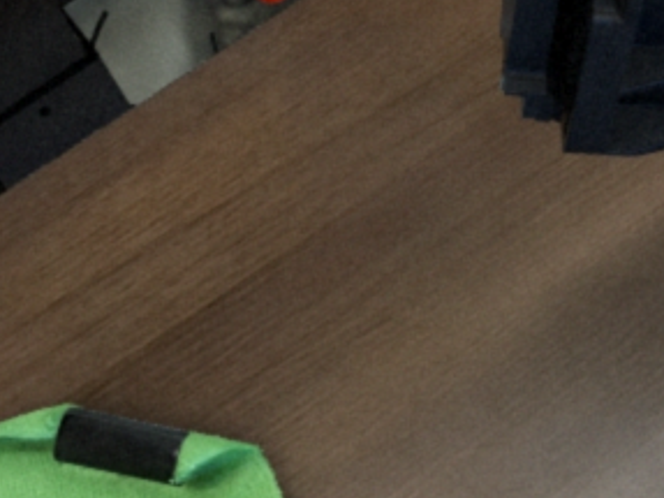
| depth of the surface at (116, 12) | 170.7 cm |
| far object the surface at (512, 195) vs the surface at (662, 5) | the surface at (512, 195) |
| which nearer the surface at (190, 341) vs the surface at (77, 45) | the surface at (190, 341) |
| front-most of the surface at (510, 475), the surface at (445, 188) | the surface at (510, 475) |
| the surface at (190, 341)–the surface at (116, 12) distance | 124.7 cm |
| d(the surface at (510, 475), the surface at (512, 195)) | 10.9 cm |
